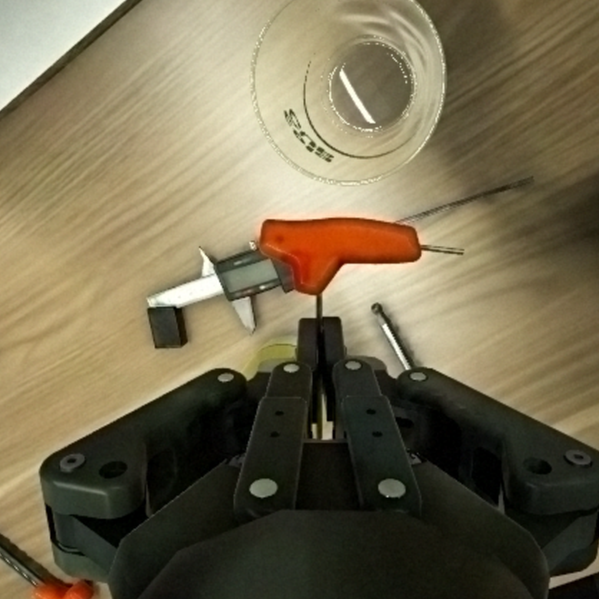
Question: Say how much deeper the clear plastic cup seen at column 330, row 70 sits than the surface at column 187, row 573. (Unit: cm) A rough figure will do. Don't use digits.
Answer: Twenty-nine centimetres

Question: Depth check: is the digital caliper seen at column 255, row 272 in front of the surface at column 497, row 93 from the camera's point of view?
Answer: No

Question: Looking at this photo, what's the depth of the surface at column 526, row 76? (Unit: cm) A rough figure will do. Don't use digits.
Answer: Thirty-five centimetres

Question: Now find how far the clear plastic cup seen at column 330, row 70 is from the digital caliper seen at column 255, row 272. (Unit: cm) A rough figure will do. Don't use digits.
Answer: Fifteen centimetres

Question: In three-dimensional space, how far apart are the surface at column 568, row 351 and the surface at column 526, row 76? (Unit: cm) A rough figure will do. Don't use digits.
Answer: Eighteen centimetres

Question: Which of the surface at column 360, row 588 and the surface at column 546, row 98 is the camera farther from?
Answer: The surface at column 546, row 98

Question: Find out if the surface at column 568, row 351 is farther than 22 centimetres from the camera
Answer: Yes

